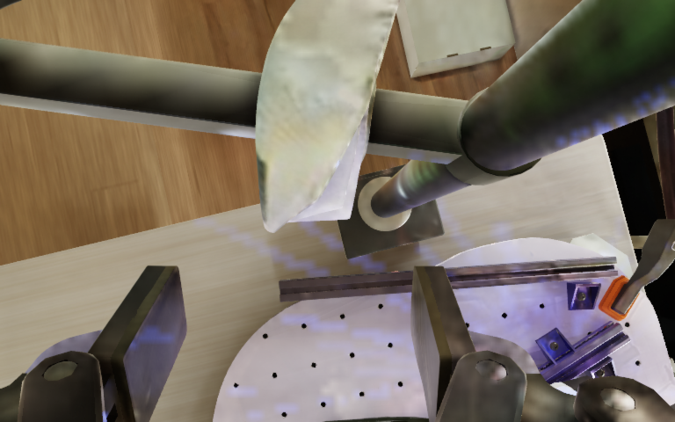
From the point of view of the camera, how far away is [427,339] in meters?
0.11

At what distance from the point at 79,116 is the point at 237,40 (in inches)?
21.70

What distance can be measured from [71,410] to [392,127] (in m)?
0.14

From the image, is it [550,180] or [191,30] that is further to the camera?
[191,30]

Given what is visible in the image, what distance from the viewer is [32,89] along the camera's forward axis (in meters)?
0.18

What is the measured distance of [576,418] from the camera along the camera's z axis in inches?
3.27

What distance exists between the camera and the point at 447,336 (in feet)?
0.33

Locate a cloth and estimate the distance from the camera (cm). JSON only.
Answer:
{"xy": [323, 84], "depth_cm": 16.7}

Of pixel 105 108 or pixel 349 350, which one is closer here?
pixel 105 108

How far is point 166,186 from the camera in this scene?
159.8cm

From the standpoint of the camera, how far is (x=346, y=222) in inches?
19.79

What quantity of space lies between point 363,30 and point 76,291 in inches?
17.98

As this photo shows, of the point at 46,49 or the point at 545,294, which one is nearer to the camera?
the point at 46,49

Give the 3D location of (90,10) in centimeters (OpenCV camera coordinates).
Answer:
(-78.3, -63.8, 162.3)

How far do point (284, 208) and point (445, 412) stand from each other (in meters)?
0.12

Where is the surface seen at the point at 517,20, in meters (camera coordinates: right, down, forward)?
(0.519, -0.550, 1.477)

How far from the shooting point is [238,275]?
1.704ft

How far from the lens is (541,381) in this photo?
0.09 metres
